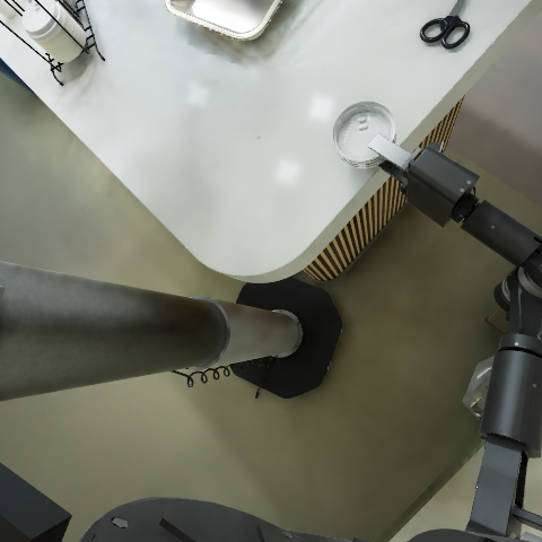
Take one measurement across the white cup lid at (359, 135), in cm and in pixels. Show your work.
Physical span: about 9.3 cm
Edges: (341, 154), (387, 108)
Span in the image = sqrt((387 - 341)^2 + (154 - 108)^2) = 65 px
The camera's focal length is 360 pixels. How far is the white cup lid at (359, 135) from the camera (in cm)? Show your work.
Depth = focal length * physical span / span in the image = 360 * 9.3 / 65 = 51.5 cm
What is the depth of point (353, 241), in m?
1.326
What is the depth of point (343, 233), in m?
1.144
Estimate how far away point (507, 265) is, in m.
1.467
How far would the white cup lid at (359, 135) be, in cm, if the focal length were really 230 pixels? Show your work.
Depth = focal length * physical span / span in the image = 230 * 9.3 / 65 = 32.9 cm
